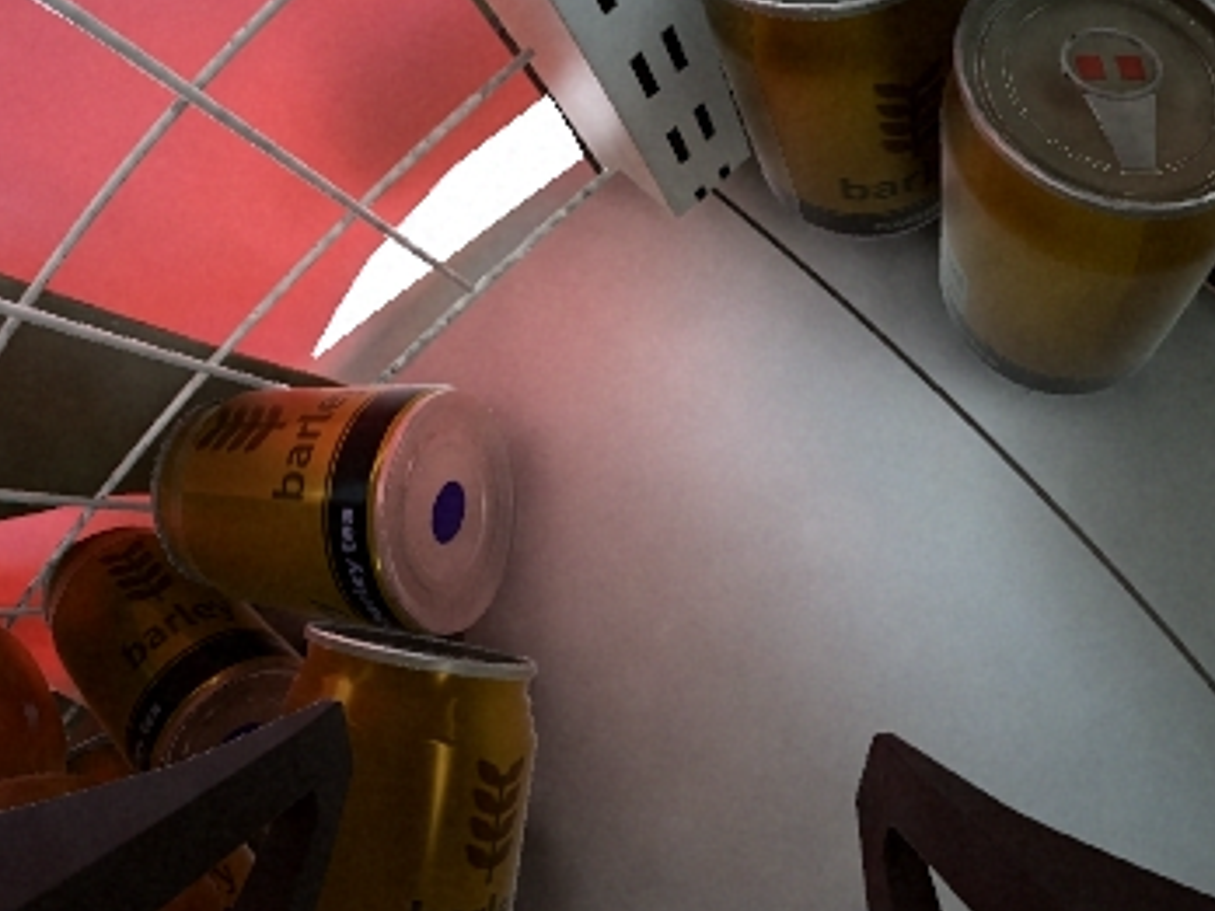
Say the depth of the gold can at 340,507. Tell me briefly.
Answer:
6.9 inches or so.
How wide is the gold can at 340,507, so I know how far to open the claw? Answer in a sentence.
Answer:
I'd estimate 2.4 inches.
